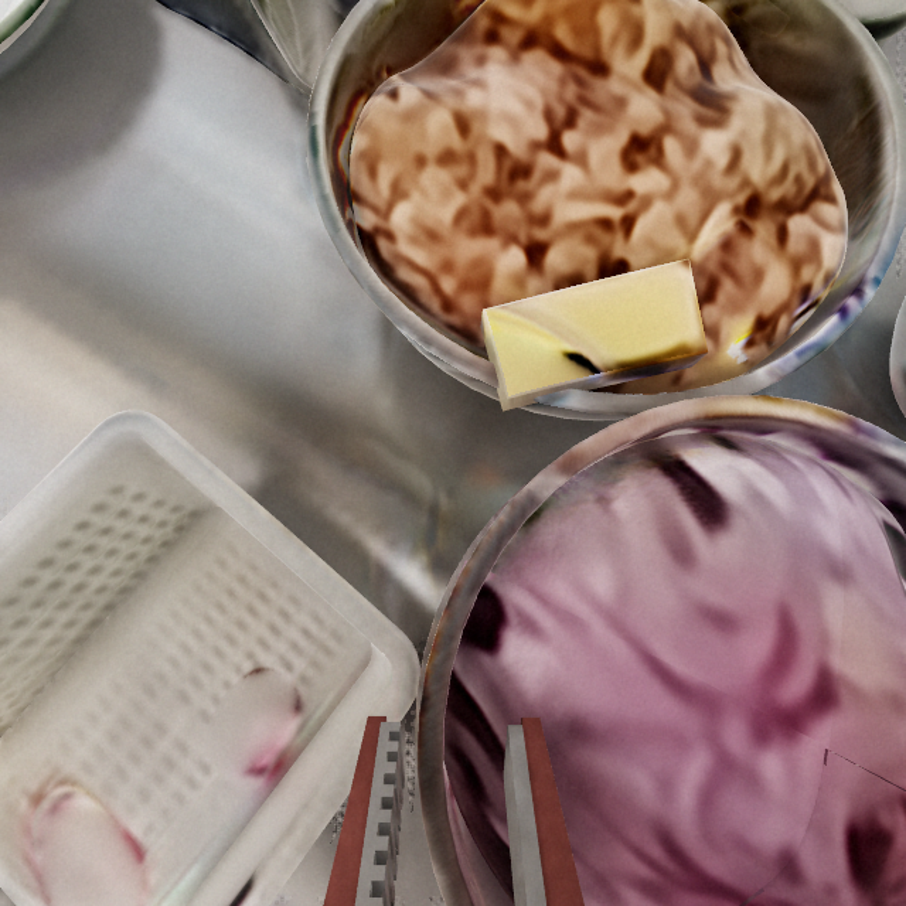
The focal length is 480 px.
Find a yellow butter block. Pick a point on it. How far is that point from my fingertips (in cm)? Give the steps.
Where the fingertips would meet: pixel (453, 748), depth ≈ 10.3 cm
Yellow butter block: pixel (624, 340), depth ≈ 16.6 cm
Forward = object depth - fingertip depth = 16.6 - 10.3 = 6.3 cm
Right of the fingertips ≈ 5.9 cm
Down from the fingertips ≈ -10.2 cm
Distance = √(forward² + right² + down²) = √(6.3² + 5.9² + (-10.2)²) = 13.4 cm
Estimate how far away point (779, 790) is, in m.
0.093
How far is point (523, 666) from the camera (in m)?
0.121
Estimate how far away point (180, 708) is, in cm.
22.3
